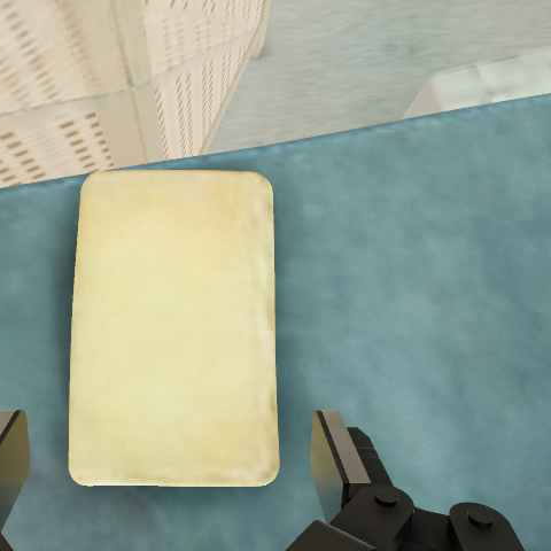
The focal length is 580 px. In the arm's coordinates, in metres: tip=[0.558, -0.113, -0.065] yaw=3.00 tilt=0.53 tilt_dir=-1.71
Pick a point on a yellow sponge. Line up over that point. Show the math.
Yellow sponge: at (183, 280)
Where the gripper would land: (172, 425)
Gap right in the picture ≈ 0.003 m
Gap up in the picture ≈ 0.049 m
Picture right, in the arm's axes = (cos(yaw), sin(yaw)) = (cos(3.00), sin(3.00)) = (-0.990, 0.141)
Picture up, in the arm's axes = (-sin(yaw), cos(yaw)) = (-0.141, -0.990)
Move = gap right · picture right + gap up · picture up = 0.003 · (-0.990, 0.141) + 0.049 · (-0.141, -0.990) = (-0.010, -0.048) m
Goal = tip + move = (0.558, -0.113) + (-0.010, -0.048) = (0.548, -0.161) m
Length of the move = √((-0.010)² + (-0.048)²) = 0.049 m
Lined up before the move (within 0.02 m)? 0.049 ≥ 0.02, so no
